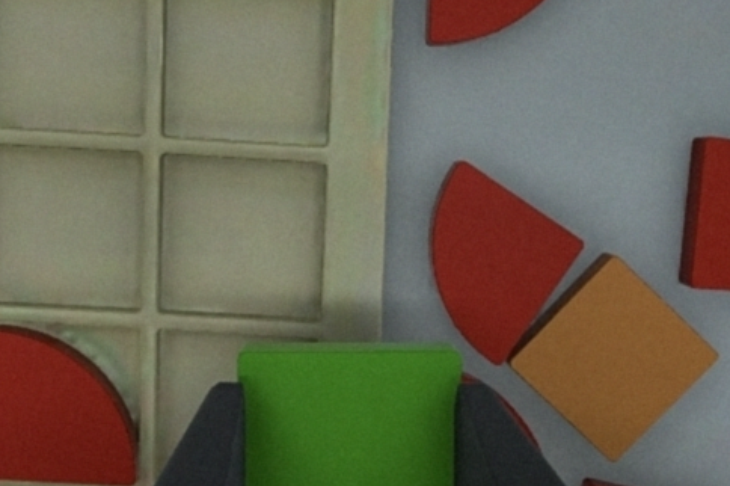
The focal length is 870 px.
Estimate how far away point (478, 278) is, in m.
0.139
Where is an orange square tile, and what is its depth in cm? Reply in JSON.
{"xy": [585, 372], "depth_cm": 14.1}
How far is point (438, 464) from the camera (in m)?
0.096
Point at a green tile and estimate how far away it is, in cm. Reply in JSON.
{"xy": [332, 444], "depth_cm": 9.6}
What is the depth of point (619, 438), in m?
0.142
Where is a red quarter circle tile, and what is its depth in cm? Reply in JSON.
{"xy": [522, 249], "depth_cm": 13.9}
